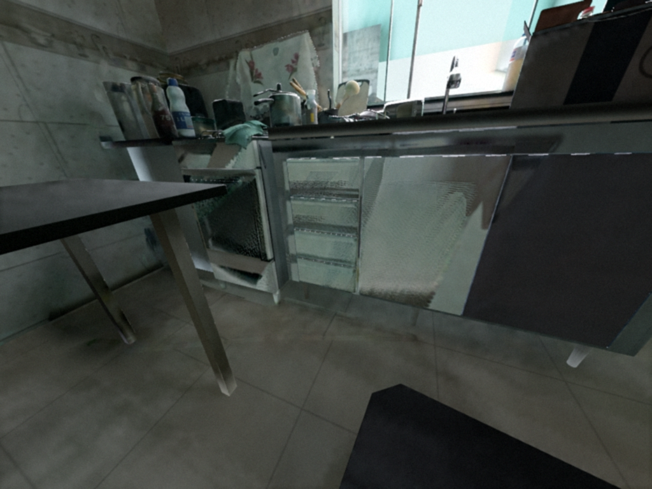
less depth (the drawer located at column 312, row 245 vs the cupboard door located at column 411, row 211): cupboard door
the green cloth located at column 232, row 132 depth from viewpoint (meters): 0.853
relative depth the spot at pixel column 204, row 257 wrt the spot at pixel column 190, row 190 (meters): 1.051
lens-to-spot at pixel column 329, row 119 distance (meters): 1.015
